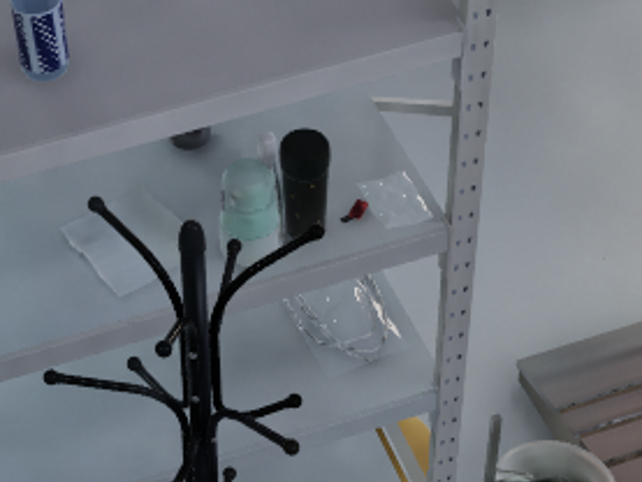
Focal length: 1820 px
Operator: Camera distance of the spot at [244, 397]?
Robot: 337 cm
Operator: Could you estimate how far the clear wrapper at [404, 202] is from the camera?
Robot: 310 cm
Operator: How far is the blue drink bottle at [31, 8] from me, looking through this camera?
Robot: 257 cm
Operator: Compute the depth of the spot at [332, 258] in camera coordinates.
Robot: 302 cm
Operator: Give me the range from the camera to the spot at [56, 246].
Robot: 304 cm
